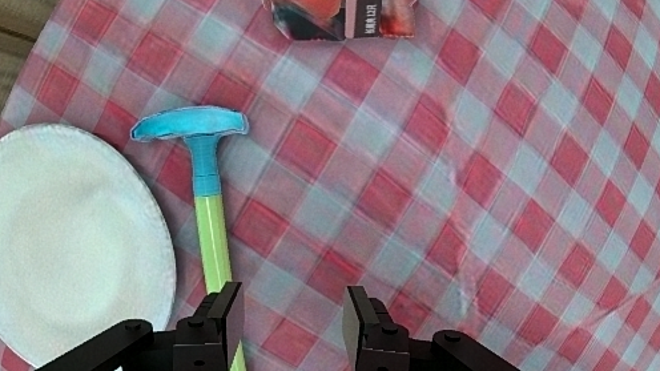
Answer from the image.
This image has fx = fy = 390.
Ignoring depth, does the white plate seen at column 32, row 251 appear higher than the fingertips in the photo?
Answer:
yes
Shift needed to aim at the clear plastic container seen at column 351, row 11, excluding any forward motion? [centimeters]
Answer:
right by 3.4, up by 14.8
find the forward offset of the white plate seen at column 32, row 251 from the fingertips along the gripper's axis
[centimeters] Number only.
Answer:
11.2
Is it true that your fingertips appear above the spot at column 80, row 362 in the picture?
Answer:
yes
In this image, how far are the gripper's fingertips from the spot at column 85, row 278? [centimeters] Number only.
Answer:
19.9
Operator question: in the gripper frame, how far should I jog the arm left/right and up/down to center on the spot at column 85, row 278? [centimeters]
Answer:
left by 16.2, down by 3.2
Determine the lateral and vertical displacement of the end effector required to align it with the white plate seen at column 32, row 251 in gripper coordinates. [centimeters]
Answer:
left by 21.3, down by 1.4
